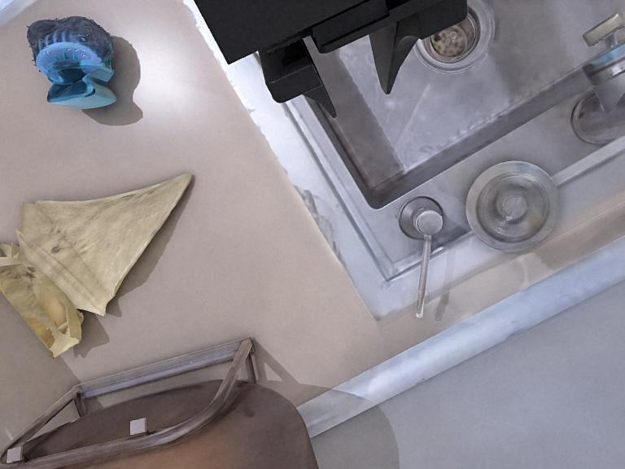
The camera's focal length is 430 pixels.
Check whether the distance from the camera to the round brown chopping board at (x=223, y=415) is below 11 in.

nope

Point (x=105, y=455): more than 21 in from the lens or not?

nope

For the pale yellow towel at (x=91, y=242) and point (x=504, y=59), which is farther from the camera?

point (x=504, y=59)

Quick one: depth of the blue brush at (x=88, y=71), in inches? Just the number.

16.5

